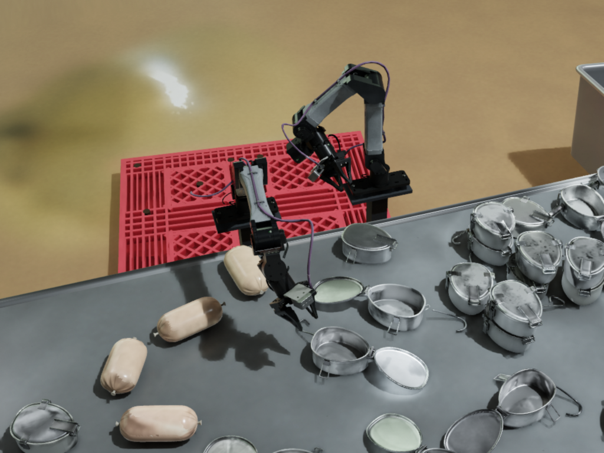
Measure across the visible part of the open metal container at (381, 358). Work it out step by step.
Physical size ≈ 30.9 cm
Edges: (312, 350), (425, 364)
Size in pixels = √((425 - 312)² + (364 - 350)²) = 114 px
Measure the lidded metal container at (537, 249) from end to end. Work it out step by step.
Physical size ≈ 13.1 cm
Edges: (514, 247), (559, 263)
Size in pixels = √((559 - 514)² + (263 - 247)²) = 48 px
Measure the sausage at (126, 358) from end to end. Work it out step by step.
Physical size ≈ 17.5 cm
Edges: (112, 395), (135, 337)
Size in pixels = √((135 - 112)² + (395 - 337)²) = 62 px
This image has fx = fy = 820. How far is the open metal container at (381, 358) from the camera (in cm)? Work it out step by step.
Distance from the camera = focal length × physical size / size in pixels = 820 × 30.9 / 114 = 222.3 cm
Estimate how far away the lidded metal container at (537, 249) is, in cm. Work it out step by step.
Distance from the camera = focal length × physical size / size in pixels = 820 × 13.1 / 48 = 223.8 cm
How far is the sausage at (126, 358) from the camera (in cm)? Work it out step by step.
Distance from the camera = focal length × physical size / size in pixels = 820 × 17.5 / 62 = 231.5 cm
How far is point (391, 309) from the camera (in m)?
2.356
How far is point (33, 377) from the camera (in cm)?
222.2
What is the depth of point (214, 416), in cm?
210.8
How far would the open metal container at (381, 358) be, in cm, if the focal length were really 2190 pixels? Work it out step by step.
Distance from the camera = focal length × physical size / size in pixels = 2190 × 30.9 / 114 = 593.6 cm
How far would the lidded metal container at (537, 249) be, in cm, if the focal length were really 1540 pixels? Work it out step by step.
Distance from the camera = focal length × physical size / size in pixels = 1540 × 13.1 / 48 = 420.3 cm
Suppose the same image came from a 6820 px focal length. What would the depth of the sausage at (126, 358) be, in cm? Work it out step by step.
Distance from the camera = focal length × physical size / size in pixels = 6820 × 17.5 / 62 = 1925.0 cm
